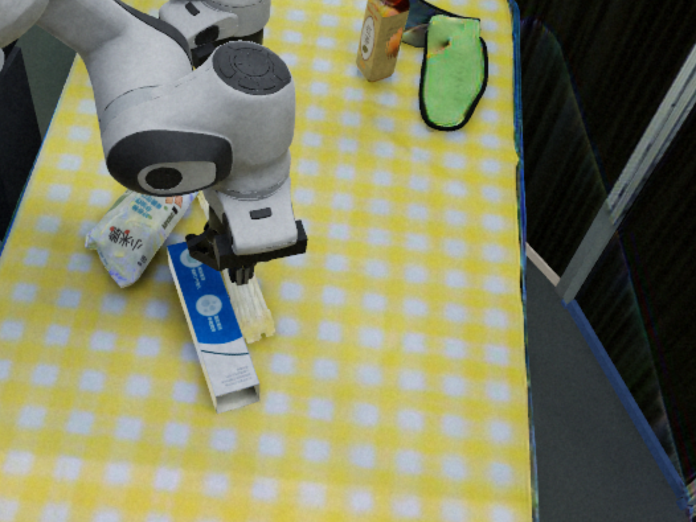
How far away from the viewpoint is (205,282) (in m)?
1.11

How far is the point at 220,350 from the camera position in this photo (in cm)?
106.0

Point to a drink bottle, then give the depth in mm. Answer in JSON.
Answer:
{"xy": [372, 61], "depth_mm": 1354}

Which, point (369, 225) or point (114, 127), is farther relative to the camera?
point (369, 225)

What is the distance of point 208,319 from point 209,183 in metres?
0.29

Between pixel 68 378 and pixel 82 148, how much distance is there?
1.159ft

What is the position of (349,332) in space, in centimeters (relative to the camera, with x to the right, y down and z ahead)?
(0.3, 9.0, 114.5)

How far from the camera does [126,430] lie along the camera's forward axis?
1040mm

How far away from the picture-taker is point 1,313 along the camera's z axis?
1.10 metres

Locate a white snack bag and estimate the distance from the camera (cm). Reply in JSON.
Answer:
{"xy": [135, 225], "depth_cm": 115.1}

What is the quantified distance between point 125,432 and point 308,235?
355 mm

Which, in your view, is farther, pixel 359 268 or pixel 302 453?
pixel 359 268

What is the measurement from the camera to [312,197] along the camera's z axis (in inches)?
49.51

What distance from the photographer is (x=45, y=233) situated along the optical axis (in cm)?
117.3

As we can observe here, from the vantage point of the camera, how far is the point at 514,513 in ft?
3.41

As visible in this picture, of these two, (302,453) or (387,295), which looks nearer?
(302,453)

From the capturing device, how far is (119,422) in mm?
1044

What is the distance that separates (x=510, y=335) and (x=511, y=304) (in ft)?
0.15

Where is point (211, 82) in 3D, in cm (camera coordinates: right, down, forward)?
(-11.9, -15.5, 77.7)
